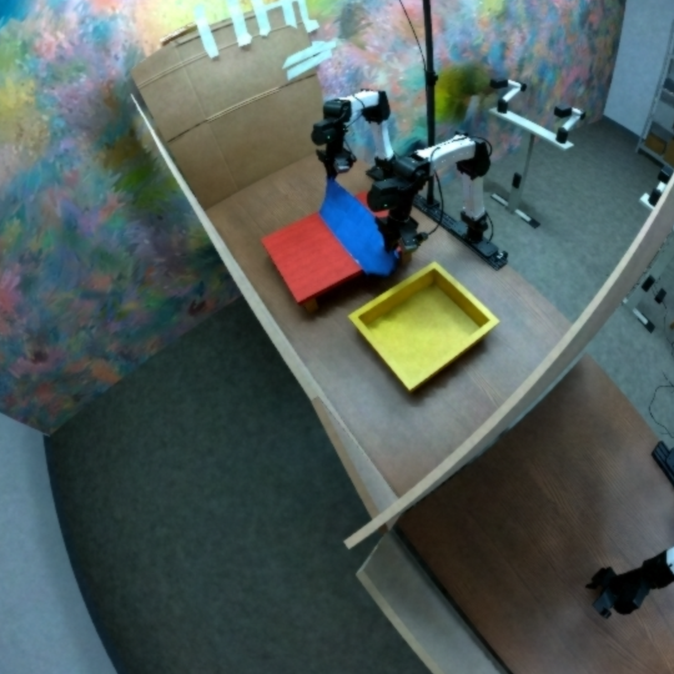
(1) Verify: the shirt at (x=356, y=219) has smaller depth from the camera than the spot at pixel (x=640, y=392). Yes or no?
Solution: yes
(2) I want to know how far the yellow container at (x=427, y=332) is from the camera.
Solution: 105.4 centimeters
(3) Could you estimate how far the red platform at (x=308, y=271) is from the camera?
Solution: 112.3 centimeters
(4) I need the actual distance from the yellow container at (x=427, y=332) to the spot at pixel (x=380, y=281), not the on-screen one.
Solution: 26.1 centimeters
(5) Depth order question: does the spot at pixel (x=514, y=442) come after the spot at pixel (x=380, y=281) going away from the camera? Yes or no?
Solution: no
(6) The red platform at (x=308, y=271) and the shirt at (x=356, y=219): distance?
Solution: 23.7 centimeters
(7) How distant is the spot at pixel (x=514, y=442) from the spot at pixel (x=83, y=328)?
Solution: 216.8 centimeters
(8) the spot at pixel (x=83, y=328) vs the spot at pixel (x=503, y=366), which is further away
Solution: the spot at pixel (x=83, y=328)
